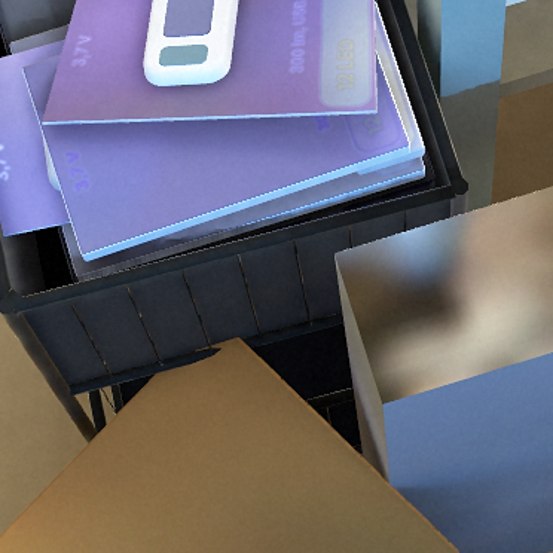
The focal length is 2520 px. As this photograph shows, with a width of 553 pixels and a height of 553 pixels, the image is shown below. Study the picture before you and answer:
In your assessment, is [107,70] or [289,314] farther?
[289,314]

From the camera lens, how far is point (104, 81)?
4.920 feet

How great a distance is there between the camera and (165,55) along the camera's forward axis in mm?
1483

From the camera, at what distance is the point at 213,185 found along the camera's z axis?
149.1 centimetres

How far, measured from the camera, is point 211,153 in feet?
4.909

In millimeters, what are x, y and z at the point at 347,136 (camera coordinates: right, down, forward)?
(42, -83, 1494)

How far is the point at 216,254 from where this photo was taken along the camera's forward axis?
4.902ft

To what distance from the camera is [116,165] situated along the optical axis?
1498 mm

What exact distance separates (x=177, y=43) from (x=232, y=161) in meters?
0.076

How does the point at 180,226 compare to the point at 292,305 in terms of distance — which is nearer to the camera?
the point at 180,226

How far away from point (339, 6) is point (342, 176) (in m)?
0.102

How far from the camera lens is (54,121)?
4.880 feet

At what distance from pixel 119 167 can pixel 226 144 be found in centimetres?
6.5

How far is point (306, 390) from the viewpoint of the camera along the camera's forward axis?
2181mm

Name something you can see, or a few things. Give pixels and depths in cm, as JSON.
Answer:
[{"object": "flat purple box", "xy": [177, 15], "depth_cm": 150.1}]

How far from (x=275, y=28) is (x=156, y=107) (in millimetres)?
87

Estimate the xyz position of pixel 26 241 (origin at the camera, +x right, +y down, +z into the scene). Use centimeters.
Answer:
(-16.5, -2.3, 165.1)

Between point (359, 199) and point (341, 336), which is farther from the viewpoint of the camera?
point (341, 336)
